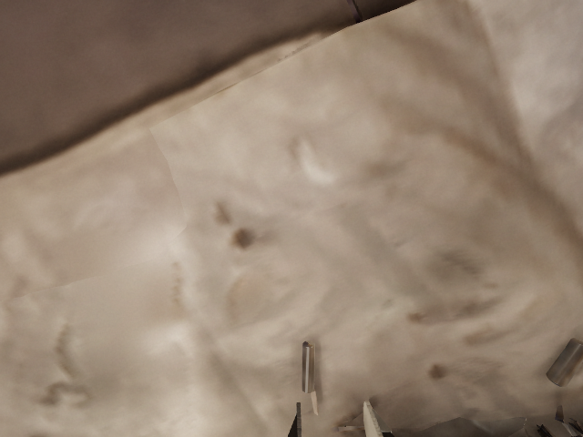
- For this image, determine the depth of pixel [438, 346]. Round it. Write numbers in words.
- nine centimetres
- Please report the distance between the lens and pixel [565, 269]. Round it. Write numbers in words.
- eight centimetres
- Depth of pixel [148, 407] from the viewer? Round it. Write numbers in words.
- ten centimetres
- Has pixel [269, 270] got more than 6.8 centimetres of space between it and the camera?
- yes
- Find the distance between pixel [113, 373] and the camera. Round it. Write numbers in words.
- nine centimetres
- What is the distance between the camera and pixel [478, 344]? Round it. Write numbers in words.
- nine centimetres
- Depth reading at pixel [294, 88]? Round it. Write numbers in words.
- seven centimetres
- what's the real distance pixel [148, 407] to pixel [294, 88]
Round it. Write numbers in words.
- eight centimetres
